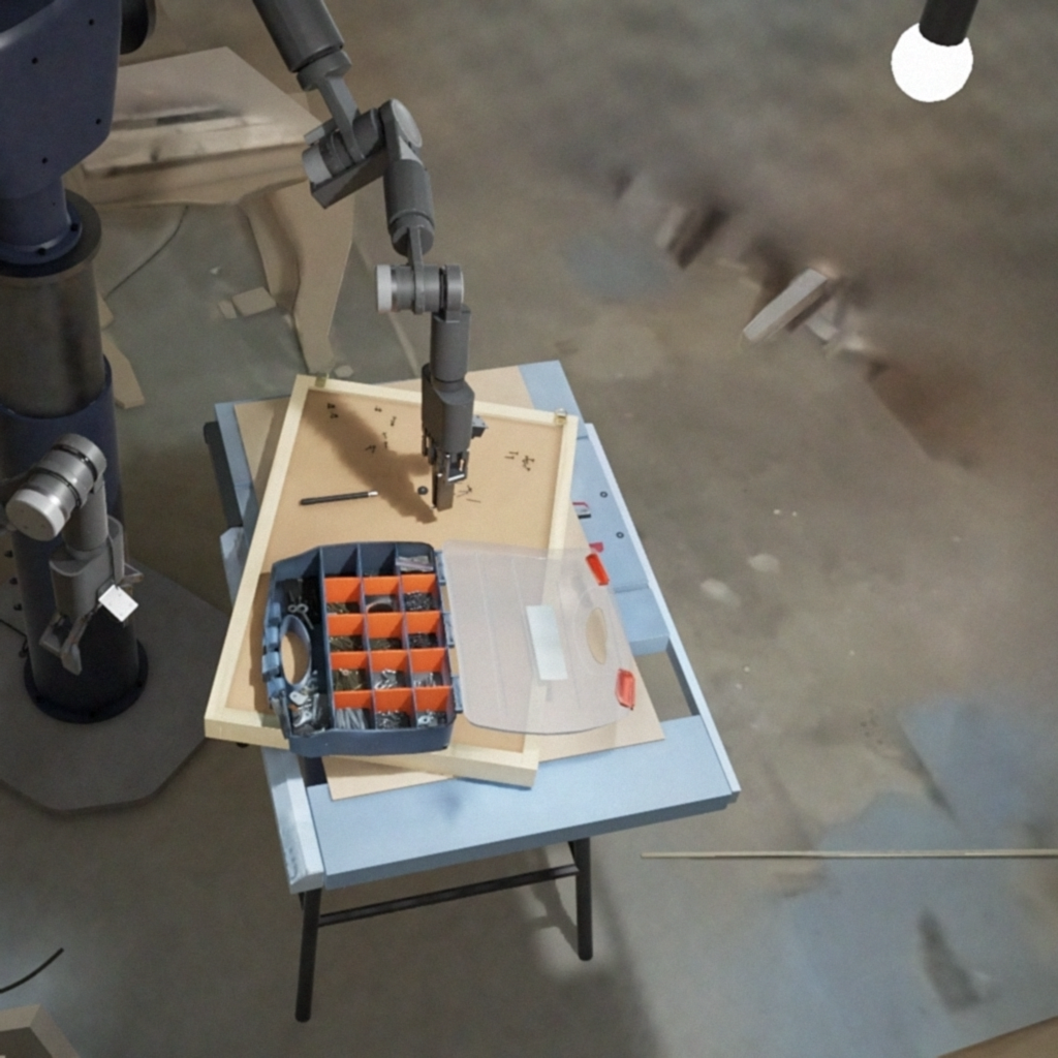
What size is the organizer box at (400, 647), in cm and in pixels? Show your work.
True span: about 45.9 cm
Edges: (262, 651), (628, 643)
Apparent span = sqrt((628 - 262)^2 + (651 - 643)^2) = 366 px
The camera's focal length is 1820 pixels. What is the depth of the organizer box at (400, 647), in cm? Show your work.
Depth = focal length * true span / apparent span = 1820 * 45.9 / 366 = 228.2 cm
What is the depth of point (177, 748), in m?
3.116
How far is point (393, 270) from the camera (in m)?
2.143
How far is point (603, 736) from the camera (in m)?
2.303
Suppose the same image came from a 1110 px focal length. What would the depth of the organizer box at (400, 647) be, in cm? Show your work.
Depth = focal length * true span / apparent span = 1110 * 45.9 / 366 = 139.2 cm
